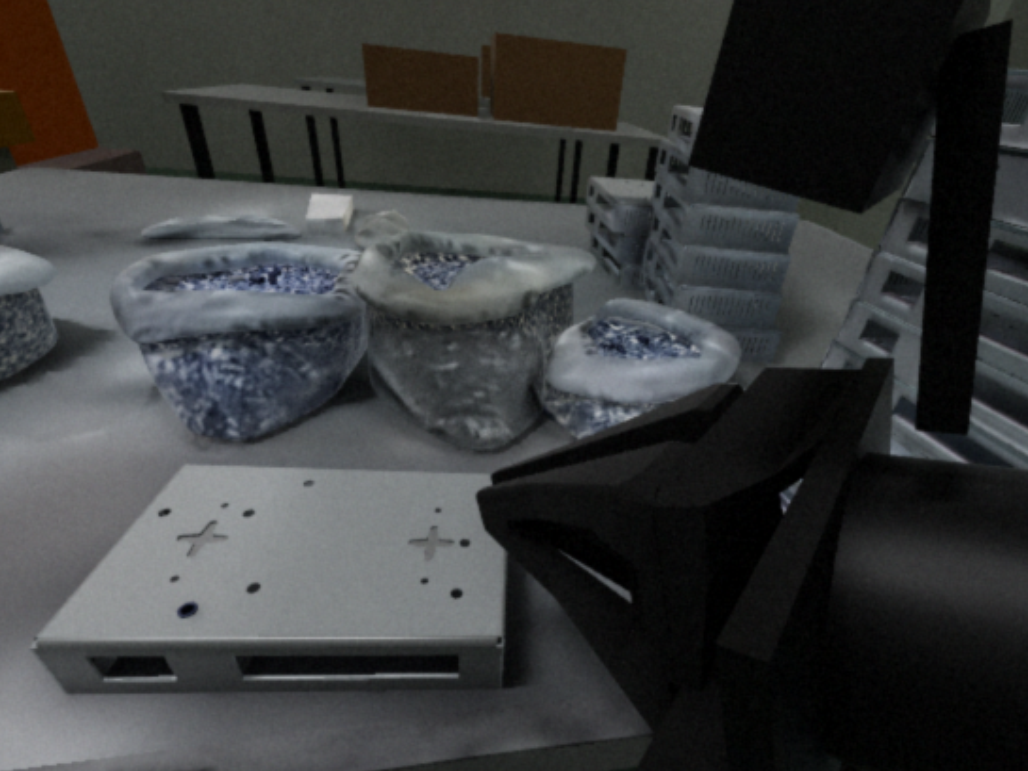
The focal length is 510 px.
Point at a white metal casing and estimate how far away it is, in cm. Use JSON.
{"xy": [314, 636], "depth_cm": 15.7}
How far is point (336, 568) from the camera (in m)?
0.178
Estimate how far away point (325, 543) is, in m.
0.187
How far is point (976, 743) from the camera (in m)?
0.068
